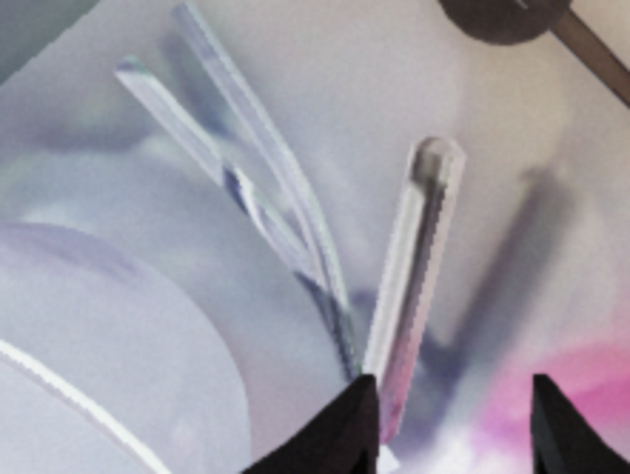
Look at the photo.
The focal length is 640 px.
Question: Point column 275, row 335 is further than point column 608, row 381 by how much, in millimetres? Leave out the unit.
Answer: 44

Question: Is distance camera to the metal whisk located at column 443, row 155 smaller than 500 millimetres? Write 1 for yes and 0 for no.
Answer: 1

Question: From where this photo was taken, how far away is point column 483, row 306, in millimetres? Leave out the unit.
Answer: 249

Question: how far away is point column 81, row 147 from the camera in this shot
In millimetres, please. Leave out the unit.
Answer: 285

Question: Where along the depth axis is point column 275, row 404, counting from the camera, in millimetres? Leave out the unit.
Answer: 295

